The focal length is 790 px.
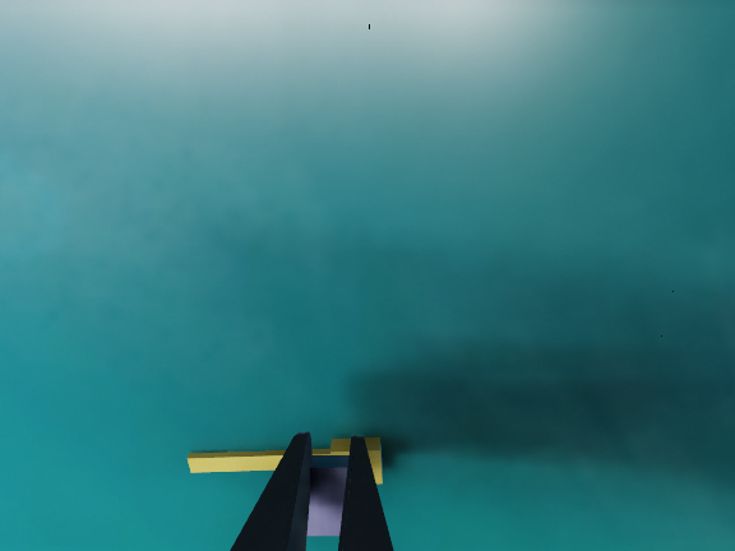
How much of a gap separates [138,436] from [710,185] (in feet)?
0.275

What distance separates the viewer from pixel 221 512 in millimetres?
124

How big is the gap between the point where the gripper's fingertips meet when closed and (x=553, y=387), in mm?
31

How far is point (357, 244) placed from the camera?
0.095 m

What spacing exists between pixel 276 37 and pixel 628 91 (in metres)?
0.038

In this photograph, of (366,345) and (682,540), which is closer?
(366,345)

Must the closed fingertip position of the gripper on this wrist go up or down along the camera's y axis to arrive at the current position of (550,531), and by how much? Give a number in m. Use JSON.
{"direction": "down", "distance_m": 0.021}

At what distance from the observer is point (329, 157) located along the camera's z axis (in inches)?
3.50

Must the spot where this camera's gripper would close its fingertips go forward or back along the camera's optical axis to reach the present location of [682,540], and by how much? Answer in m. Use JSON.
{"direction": "forward", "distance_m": 0.023}

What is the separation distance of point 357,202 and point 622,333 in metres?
0.039

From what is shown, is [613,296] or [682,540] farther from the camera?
[682,540]

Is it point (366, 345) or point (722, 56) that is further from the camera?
point (366, 345)

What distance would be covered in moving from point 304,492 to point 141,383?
0.030m

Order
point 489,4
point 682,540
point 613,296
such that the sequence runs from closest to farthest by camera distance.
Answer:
point 489,4, point 613,296, point 682,540

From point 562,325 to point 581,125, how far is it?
0.028 meters

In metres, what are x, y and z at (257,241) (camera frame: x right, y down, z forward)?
(-0.013, -0.004, 0.096)

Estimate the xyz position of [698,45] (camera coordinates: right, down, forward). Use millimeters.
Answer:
(34, -24, 80)

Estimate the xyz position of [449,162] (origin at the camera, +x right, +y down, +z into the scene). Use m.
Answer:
(0.009, -0.013, 0.089)

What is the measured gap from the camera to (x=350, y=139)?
0.287 ft

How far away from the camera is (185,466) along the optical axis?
4.66 inches

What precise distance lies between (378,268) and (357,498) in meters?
0.028

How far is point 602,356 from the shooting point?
0.342 feet

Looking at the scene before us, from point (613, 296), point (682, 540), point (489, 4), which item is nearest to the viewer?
point (489, 4)

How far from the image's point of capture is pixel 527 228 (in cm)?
9.3

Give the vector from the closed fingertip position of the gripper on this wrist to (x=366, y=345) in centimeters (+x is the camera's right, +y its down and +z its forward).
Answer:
(0.4, -1.1, 0.2)

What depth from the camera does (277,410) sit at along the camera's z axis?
111mm

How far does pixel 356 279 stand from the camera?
98 millimetres
